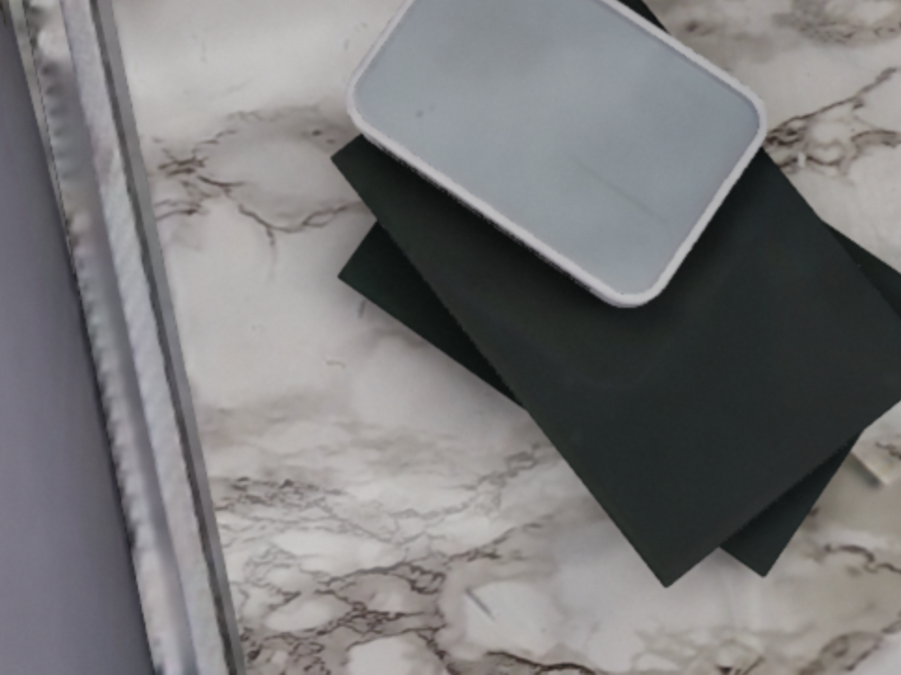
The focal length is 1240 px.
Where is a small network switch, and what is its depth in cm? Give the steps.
Location: (519, 101)
Edges: (399, 6), (711, 218)
Apparent size = sqrt((711 - 399)^2 + (218 - 6)^2) = 377 px
Physical size: about 10.3 cm
Depth = focal length * physical size / apparent size = 1240 * 10.3 / 377 = 33.9 cm
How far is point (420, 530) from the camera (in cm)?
40.7
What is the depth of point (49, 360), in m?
0.43
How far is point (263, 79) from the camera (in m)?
0.42
